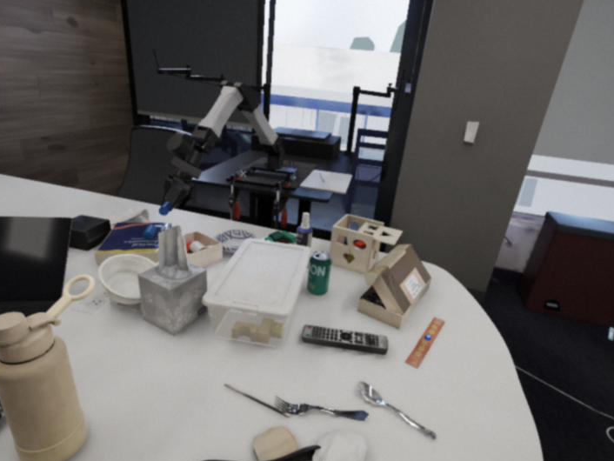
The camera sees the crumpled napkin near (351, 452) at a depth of 0.598 metres.
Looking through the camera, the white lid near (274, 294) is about 0.851 metres away.
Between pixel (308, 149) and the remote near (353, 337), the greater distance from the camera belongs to pixel (308, 149).
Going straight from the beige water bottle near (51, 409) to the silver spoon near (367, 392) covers 0.543 metres.
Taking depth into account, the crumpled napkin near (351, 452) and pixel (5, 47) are 2.770 metres apart.
